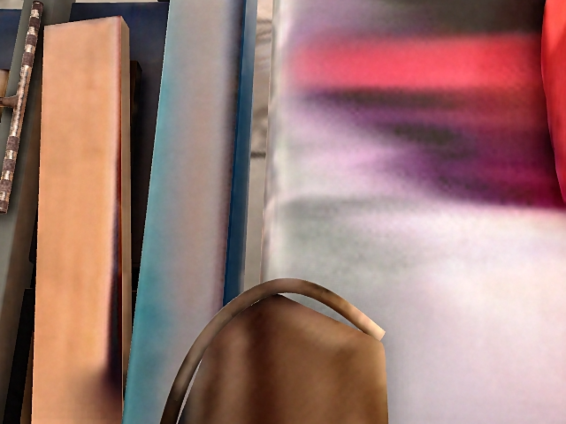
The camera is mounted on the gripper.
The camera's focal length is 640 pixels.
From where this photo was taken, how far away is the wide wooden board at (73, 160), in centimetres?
44.9 cm
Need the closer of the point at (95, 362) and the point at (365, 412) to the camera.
the point at (365, 412)
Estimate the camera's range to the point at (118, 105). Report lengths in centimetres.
45.5 cm
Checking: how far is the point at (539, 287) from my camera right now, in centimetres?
19.1 cm
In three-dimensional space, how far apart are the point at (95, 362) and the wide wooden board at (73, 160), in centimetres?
14.1 cm
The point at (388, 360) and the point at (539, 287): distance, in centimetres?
5.1 cm
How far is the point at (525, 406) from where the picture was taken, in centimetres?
18.1 cm
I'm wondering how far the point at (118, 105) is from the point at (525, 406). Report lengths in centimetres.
35.7 cm
